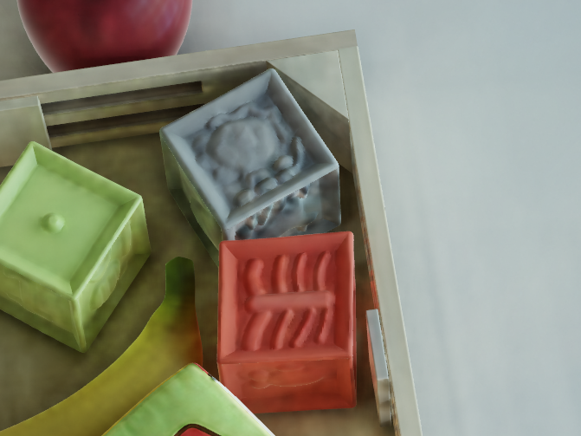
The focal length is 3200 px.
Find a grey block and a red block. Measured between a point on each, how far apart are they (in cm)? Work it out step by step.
Grey block: pixel (242, 169), depth: about 129.0 cm
Red block: pixel (306, 332), depth: about 125.8 cm
Difference in the image plane: about 7.0 cm
Depth difference = 129.0 - 125.8 = 3.2 cm
Straight-line distance = sqrt(difference in the image plane^2 + depth difference^2) = sqrt(7.0^2 + 3.2^2) = 7.7 cm
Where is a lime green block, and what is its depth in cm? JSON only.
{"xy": [62, 226], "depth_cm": 128.5}
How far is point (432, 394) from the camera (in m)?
1.303
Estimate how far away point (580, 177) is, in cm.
134.0
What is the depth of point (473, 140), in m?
1.351
